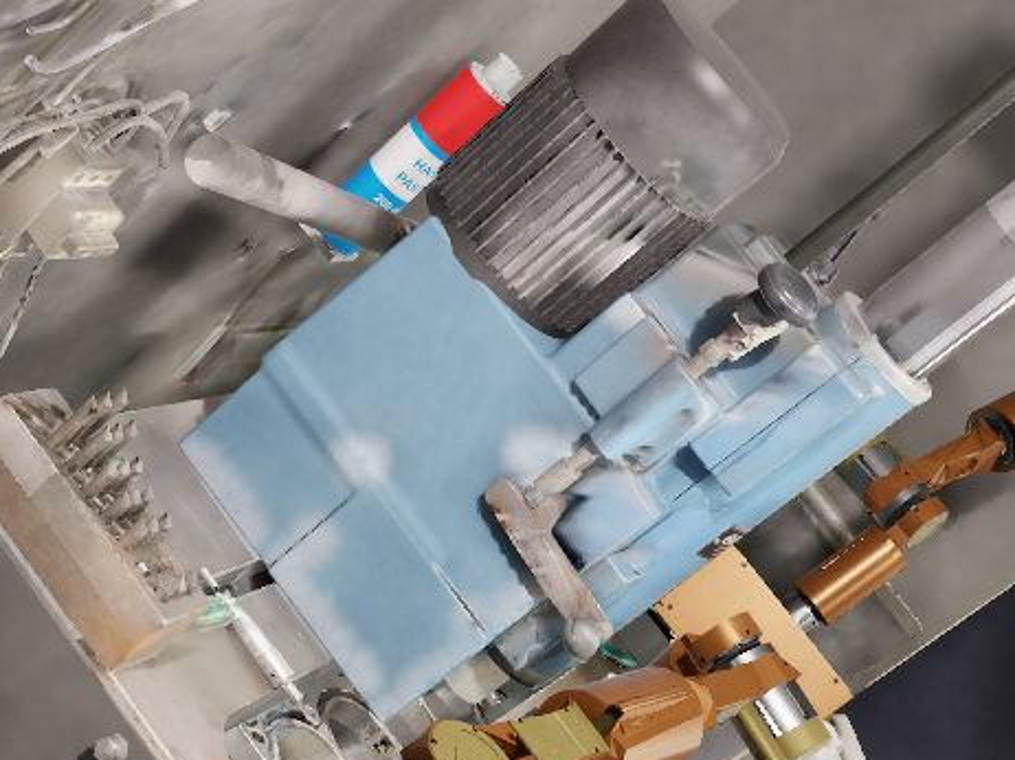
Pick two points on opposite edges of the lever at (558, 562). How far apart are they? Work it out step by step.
Real size ~ 13.3 cm
Opposite edges: (513, 478), (602, 643)
Size in pixels = sqrt((602 - 513)**2 + (643 - 478)**2) = 187 px
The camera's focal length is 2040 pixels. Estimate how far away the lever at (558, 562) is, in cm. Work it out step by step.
Depth = focal length * real size / size in pixels = 2040 * 13.3 / 187 = 145.1 cm
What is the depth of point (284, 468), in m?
1.53
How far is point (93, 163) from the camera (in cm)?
129.1
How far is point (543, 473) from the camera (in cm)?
143.7
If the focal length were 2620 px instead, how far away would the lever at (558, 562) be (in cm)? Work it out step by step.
Depth = focal length * real size / size in pixels = 2620 * 13.3 / 187 = 186.3 cm
